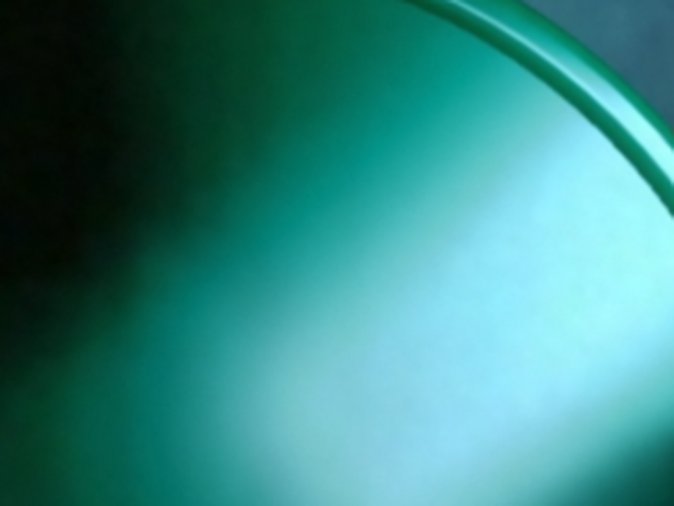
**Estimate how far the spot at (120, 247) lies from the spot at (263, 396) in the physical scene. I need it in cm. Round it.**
1 cm.

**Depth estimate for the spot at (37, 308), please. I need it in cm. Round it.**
7 cm.

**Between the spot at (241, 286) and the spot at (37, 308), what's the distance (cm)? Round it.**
1 cm.

